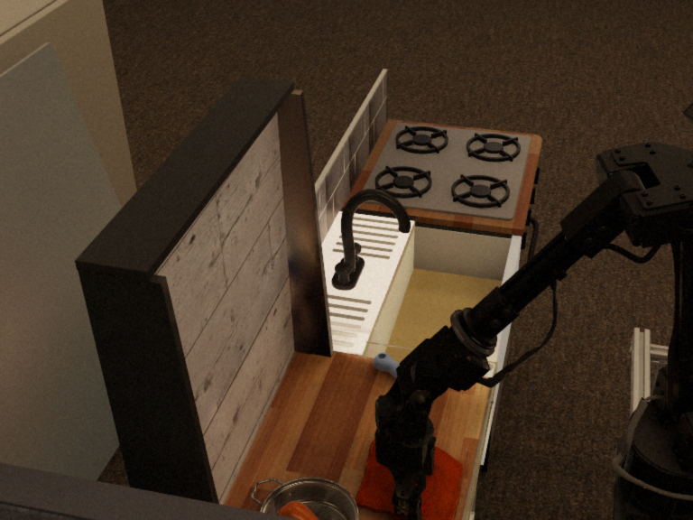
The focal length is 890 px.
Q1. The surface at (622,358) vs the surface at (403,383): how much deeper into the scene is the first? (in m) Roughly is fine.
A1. 1.1 m

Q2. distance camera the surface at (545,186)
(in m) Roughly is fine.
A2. 2.5 m

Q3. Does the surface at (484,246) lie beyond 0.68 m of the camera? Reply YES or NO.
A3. YES

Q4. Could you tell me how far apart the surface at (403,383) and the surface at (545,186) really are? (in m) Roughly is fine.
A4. 1.8 m

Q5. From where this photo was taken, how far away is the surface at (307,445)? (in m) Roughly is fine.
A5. 1.0 m

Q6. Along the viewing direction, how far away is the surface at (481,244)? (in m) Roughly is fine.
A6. 1.4 m

